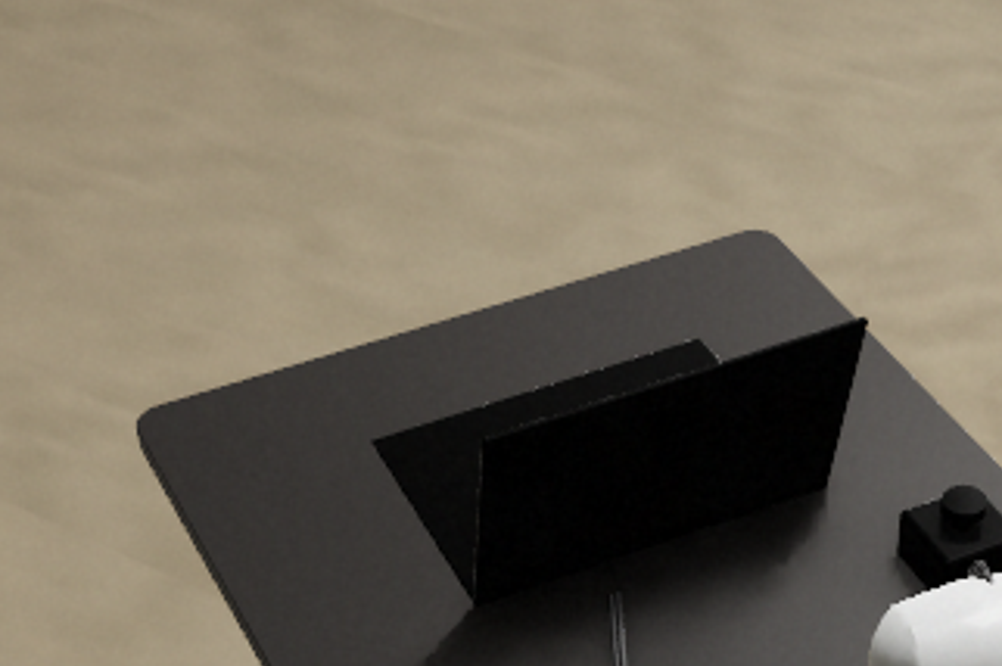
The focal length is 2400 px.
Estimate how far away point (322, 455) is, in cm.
215.8
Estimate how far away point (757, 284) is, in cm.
237.1
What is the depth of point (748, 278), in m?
2.378
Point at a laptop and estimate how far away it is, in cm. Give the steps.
Pixel: (614, 483)
Edge pixels: (423, 524), (852, 381)
Size in pixels = √((852 - 423)² + (524 - 381)²) = 452 px
Actual size ≈ 39.9 cm
Depth = focal length · actual size / size in pixels = 2400 · 39.9 / 452 = 211.9 cm
